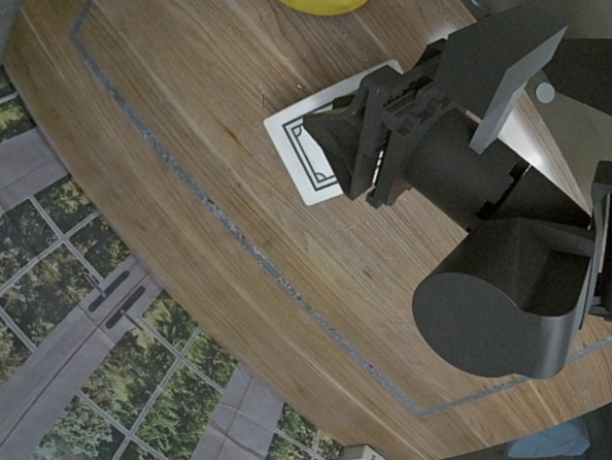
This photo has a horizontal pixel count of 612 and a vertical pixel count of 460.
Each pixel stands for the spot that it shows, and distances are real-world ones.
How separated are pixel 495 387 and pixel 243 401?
52.1cm

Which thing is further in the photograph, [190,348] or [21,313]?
[190,348]

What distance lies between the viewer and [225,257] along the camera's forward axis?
63.4 cm

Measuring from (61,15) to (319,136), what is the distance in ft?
2.093

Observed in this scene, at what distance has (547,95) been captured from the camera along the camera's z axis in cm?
76.6

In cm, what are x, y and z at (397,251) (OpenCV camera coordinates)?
(13.3, 3.1, 52.0)

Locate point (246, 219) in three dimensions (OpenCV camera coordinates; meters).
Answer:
(-0.095, -0.017, 0.579)

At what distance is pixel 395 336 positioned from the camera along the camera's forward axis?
23.61 inches

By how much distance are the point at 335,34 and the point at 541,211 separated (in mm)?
348

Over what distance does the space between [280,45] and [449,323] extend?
16.23 inches

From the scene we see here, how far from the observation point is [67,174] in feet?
2.256

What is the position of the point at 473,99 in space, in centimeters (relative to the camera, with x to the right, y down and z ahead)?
(6.2, -4.9, 12.0)

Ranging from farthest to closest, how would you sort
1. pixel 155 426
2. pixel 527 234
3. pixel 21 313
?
pixel 155 426 → pixel 21 313 → pixel 527 234

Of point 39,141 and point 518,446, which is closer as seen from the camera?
point 39,141

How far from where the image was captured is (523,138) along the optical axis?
386 millimetres

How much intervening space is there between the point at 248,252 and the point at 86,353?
0.355 meters

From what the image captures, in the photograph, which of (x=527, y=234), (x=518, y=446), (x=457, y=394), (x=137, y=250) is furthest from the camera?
(x=518, y=446)

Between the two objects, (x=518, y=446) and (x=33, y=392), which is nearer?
(x=33, y=392)

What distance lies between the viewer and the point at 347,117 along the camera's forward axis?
0.206 meters

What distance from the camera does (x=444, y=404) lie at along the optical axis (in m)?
0.652

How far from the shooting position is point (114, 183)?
2.115 feet

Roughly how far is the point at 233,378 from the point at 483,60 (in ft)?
2.559

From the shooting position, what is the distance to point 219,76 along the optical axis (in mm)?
477
